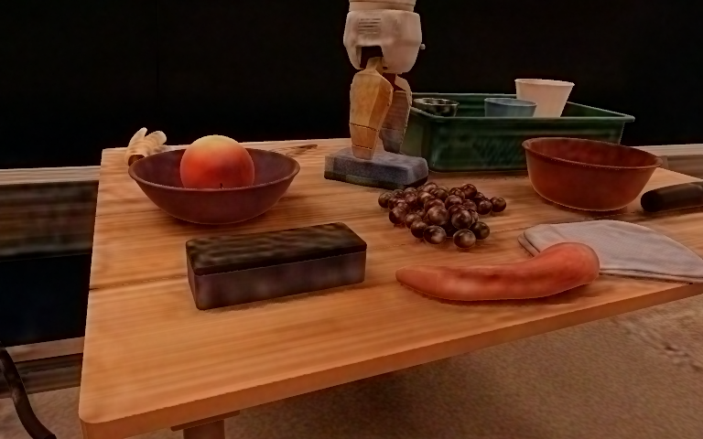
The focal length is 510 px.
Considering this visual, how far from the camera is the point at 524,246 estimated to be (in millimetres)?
462

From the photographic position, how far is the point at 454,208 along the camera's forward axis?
47.2cm

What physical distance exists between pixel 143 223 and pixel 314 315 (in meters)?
0.23

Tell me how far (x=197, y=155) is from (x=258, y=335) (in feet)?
0.75

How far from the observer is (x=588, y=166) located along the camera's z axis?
0.53m

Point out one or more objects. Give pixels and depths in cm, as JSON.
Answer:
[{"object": "purple bowl", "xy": [208, 202], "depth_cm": 44.4}, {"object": "black eraser block", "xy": [242, 269], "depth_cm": 34.1}, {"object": "dark purple grapes", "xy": [423, 216], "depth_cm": 50.1}, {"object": "orange red chili pepper", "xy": [570, 257], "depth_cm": 37.6}, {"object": "reddish-brown bowl", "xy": [570, 176], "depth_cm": 54.3}]

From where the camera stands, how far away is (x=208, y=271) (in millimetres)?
332

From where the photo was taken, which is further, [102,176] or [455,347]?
[102,176]

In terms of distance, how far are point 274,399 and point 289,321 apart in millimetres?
62

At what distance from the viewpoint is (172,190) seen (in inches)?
17.10

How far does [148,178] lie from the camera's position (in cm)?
51.3

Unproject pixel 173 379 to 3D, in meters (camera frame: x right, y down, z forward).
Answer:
(-0.097, 0.087, 0.275)

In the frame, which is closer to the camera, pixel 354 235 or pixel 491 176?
pixel 354 235

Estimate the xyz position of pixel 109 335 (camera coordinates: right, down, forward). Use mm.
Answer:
(-148, 71, 310)

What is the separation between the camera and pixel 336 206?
552 mm

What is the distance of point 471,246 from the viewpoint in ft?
1.49

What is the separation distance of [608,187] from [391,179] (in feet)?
0.77
